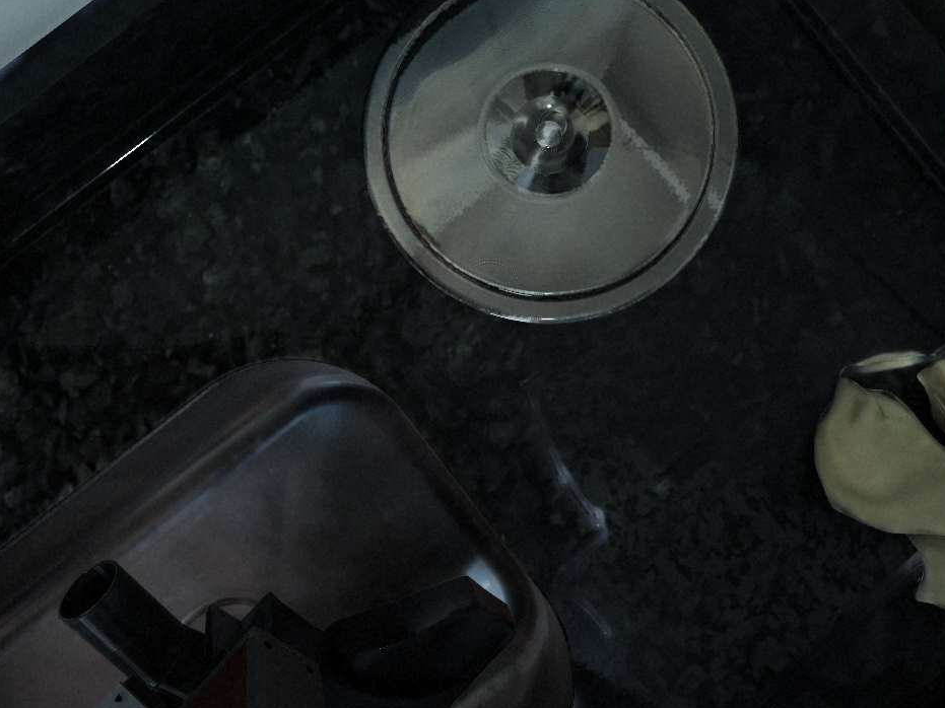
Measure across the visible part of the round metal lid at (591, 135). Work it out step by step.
True span ≈ 20.3 cm
Endpoints: (384, 135), (713, 135)
Apparent span = 713 - 384 = 329 px
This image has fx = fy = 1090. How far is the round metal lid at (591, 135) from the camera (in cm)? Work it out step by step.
Distance from the camera = focal length × true span / apparent span = 1090 × 20.3 / 329 = 67.3 cm
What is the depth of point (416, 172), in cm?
67.2
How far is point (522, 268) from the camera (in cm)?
66.7
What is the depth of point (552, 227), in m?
0.666
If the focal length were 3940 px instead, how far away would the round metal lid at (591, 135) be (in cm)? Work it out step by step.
Distance from the camera = focal length × true span / apparent span = 3940 × 20.3 / 329 = 243.1 cm
